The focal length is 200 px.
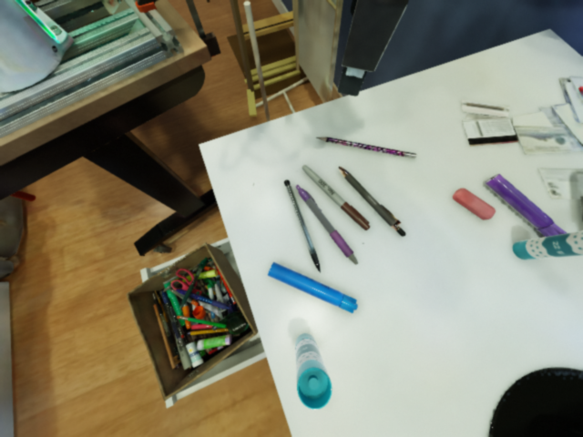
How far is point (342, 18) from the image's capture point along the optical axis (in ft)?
3.15

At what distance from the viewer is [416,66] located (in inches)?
28.10

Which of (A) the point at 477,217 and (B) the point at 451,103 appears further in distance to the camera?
(B) the point at 451,103

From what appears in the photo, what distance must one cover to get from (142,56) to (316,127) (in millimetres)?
369

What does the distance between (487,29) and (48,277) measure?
192.0 centimetres

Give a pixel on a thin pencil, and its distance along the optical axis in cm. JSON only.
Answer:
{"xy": [393, 151], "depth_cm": 32.1}

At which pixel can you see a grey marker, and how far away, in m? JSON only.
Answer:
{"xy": [352, 209], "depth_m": 0.288}

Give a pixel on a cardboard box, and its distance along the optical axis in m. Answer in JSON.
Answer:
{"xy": [175, 384], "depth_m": 0.420}

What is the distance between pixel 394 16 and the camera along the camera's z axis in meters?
0.11

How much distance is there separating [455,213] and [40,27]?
715mm

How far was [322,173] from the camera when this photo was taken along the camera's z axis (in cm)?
31.9

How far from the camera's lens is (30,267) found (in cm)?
99.3

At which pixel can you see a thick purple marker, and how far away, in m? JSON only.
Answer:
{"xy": [501, 188], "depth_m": 0.293}

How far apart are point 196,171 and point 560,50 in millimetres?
1322

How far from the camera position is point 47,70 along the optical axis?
0.33m

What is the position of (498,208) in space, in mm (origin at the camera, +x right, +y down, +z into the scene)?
(313, -14, 301)

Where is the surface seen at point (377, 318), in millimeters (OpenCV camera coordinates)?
(111, 129, 258)

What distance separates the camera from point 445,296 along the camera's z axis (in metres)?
0.27

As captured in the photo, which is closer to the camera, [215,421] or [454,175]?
[454,175]

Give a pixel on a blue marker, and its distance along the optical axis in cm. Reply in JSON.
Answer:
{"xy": [296, 281], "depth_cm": 25.1}

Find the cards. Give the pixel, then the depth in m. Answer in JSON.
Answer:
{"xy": [494, 128], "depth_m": 0.339}

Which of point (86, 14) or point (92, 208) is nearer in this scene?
point (86, 14)

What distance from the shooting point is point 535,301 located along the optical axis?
0.26 metres
